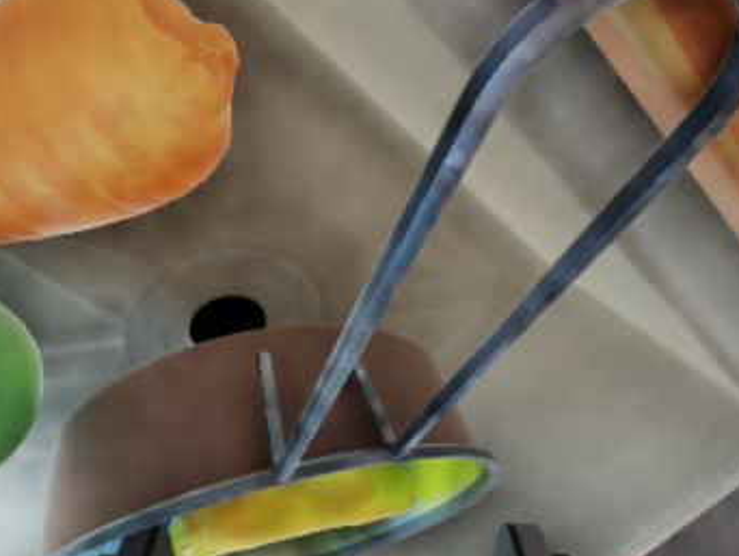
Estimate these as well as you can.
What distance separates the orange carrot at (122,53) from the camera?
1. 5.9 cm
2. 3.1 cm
1. 5.9 cm
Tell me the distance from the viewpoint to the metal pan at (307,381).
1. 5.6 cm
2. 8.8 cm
2. 8.8 cm
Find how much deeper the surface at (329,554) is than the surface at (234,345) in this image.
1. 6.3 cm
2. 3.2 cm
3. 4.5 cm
1. 6.3 cm
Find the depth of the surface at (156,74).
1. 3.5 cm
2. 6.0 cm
2. 6.0 cm
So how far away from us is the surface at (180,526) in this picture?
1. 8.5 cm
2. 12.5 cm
2. 12.5 cm
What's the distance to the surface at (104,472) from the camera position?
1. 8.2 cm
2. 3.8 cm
1. 8.2 cm
